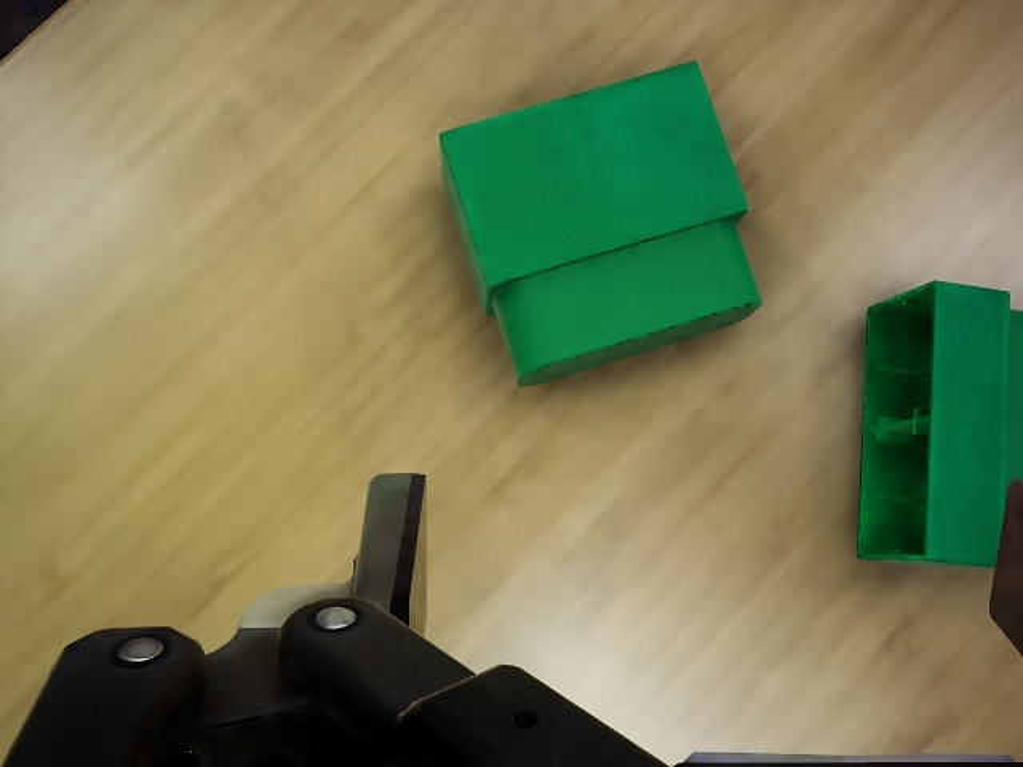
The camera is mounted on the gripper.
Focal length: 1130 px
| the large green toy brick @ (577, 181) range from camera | 0.26 m |
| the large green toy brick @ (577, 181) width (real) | 0.06 m |
